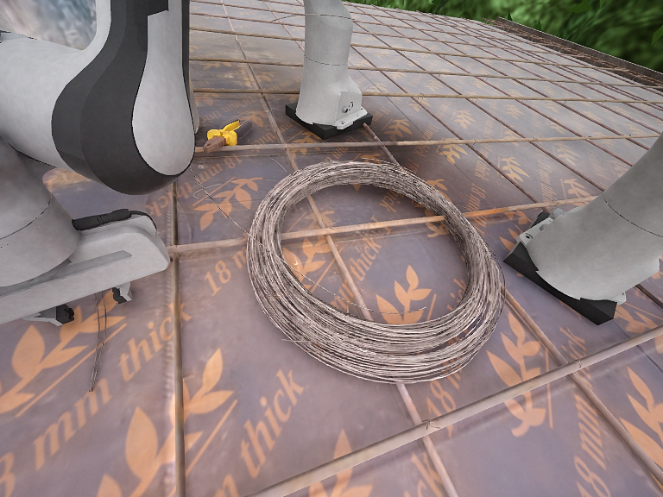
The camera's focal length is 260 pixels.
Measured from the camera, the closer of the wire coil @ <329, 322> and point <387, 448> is point <387, 448>.
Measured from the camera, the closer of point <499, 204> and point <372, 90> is point <499, 204>.
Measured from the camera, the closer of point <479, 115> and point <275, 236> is point <275, 236>.
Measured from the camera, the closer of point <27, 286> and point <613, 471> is point <27, 286>.
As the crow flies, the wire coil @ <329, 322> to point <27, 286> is 311 mm.
